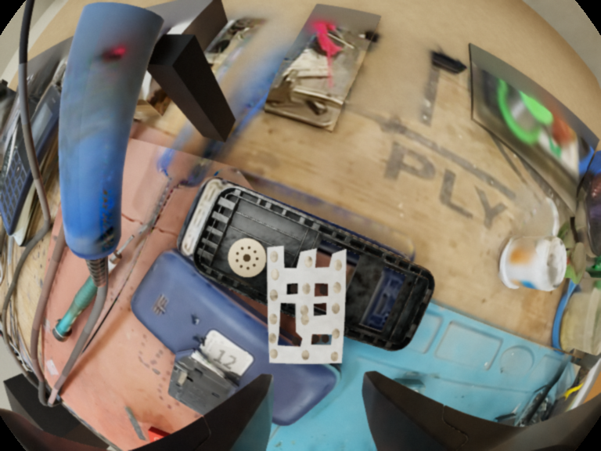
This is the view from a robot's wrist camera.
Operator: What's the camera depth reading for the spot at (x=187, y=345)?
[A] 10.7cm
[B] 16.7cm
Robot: A
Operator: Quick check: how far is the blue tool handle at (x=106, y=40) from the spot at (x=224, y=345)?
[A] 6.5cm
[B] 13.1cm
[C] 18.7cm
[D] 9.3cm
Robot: B
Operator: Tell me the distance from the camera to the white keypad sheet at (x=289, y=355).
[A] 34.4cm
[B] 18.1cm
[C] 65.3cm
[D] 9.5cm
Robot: D
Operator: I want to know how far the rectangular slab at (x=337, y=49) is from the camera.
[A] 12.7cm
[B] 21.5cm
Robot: A
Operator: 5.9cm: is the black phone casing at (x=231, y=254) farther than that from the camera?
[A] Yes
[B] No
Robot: A
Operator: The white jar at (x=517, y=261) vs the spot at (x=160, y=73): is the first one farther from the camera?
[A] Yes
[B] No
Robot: A
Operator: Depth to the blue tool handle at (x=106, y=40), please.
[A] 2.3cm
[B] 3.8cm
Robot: B
